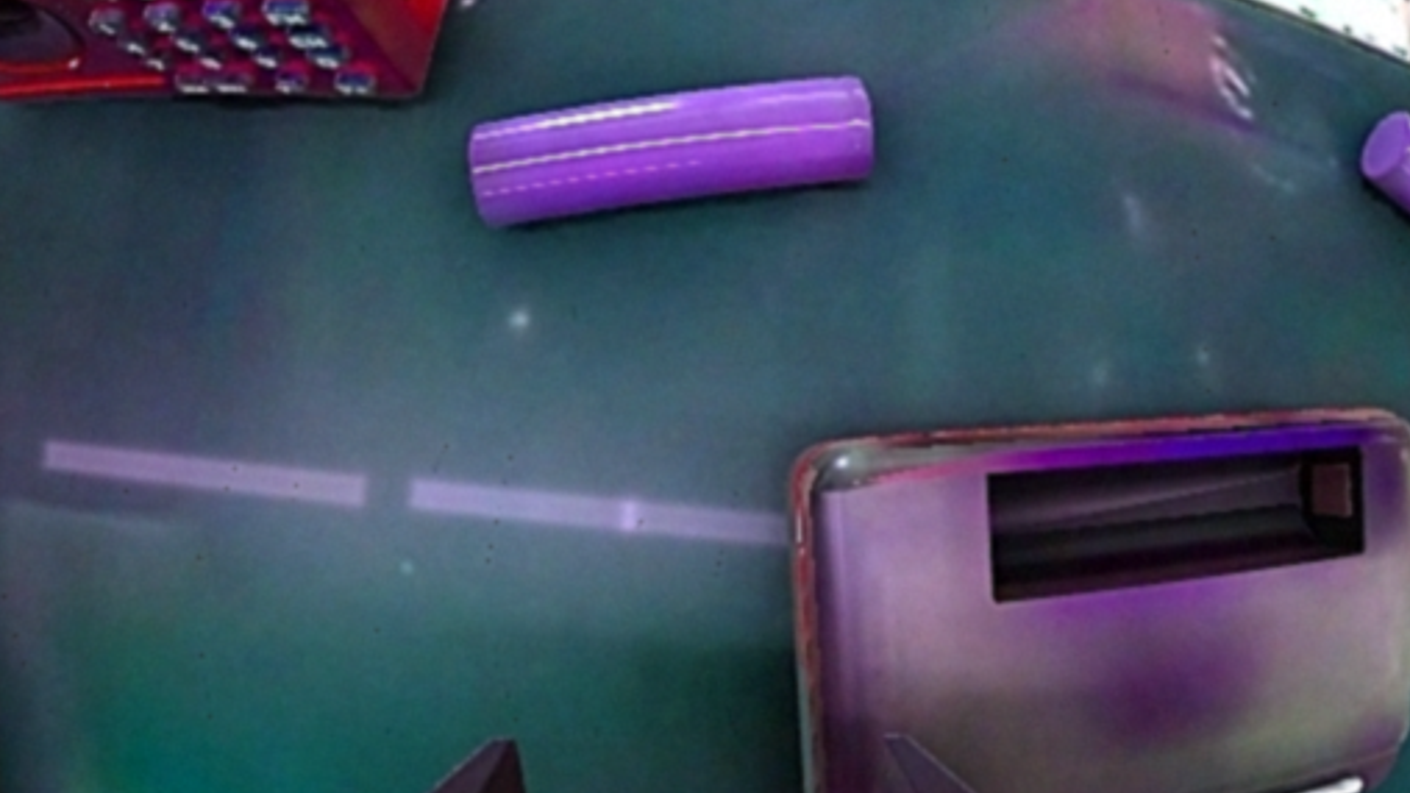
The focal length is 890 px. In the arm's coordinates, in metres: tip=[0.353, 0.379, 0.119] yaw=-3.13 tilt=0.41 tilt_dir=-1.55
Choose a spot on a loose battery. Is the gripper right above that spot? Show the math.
Loose battery: pixel (557, 171)
Spot straight below the gripper: (701, 685)
Offset right in the image ≈ -0.022 m
Offset up in the image ≈ 0.086 m
Image right, in the arm's axes = (cos(yaw), sin(yaw)) = (cos(-3.13), sin(-3.13)) = (-1.000, -0.012)
Image up, in the arm's axes = (-sin(yaw), cos(yaw)) = (0.012, -1.000)
Move = offset right × image right + offset up × image up = -0.022 × (-1.000, -0.012) + 0.086 × (0.012, -1.000) = (0.023, -0.086) m
Goal = tip + move = (0.353, 0.379) + (0.023, -0.086) = (0.376, 0.293) m
Length of the move = √(0.023² + (-0.086)²) = 0.089 m
Lined up (within 0.02 m)? 0.089 ≥ 0.02, so no
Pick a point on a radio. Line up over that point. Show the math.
Radio: pixel (1141, 605)
Spot straight below the gripper: (701, 685)
Offset right in the image ≈ 0.065 m
Offset up in the image ≈ 0.018 m
Image right, in the arm's axes = (cos(yaw), sin(yaw)) = (cos(-3.13), sin(-3.13)) = (-1.000, -0.012)
Image up, in the arm's axes = (-sin(yaw), cos(yaw)) = (0.012, -1.000)
Move = offset right × image right + offset up × image up = 0.065 × (-1.000, -0.012) + 0.018 × (0.012, -1.000) = (-0.065, -0.019) m
Goal = tip + move = (0.353, 0.379) + (-0.065, -0.019) = (0.288, 0.360) m
Length of the move = √((-0.065)² + (-0.019)²) = 0.068 m
Lined up to begin with (within 0.02 m)? 0.068 ≥ 0.02, so no
